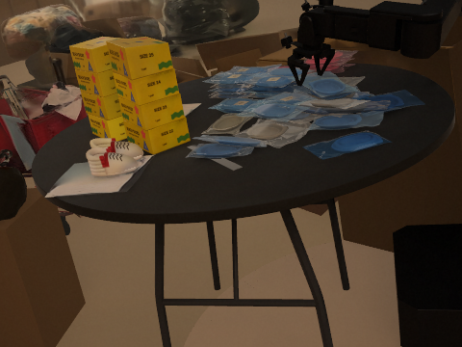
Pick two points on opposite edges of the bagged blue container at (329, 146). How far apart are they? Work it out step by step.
Actual size ≈ 20.0 cm
Edges: (311, 153), (381, 135)
Size in pixels = √((381 − 311)² + (153 − 135)²) = 72 px
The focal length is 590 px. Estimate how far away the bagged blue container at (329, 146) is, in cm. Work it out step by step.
Depth = focal length × actual size / size in pixels = 590 × 20.0 / 72 = 163.9 cm
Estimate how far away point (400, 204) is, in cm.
271.1
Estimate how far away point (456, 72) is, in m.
2.341
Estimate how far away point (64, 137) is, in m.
2.267
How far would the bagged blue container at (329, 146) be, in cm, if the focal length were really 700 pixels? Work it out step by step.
Depth = focal length × actual size / size in pixels = 700 × 20.0 / 72 = 194.4 cm
